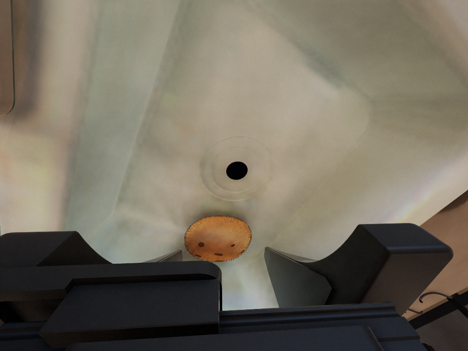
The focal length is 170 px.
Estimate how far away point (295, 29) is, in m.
0.095
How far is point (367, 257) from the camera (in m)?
0.049
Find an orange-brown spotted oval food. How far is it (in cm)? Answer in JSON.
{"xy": [215, 238], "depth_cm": 13.4}
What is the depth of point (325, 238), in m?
0.136
